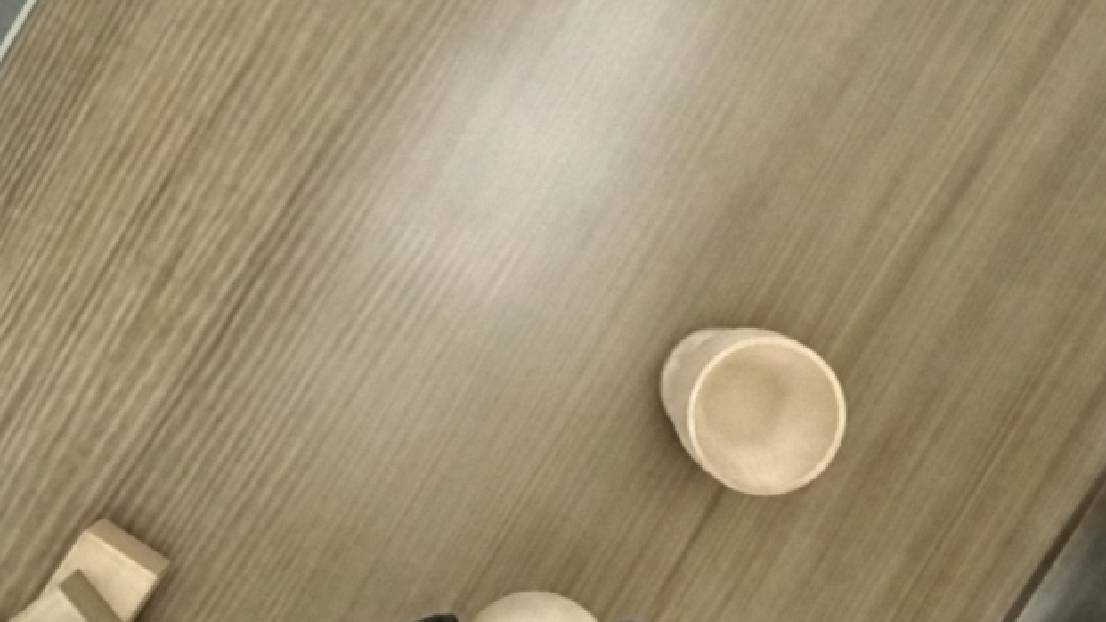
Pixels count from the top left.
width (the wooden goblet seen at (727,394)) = 5 cm
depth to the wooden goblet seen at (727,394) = 27 cm
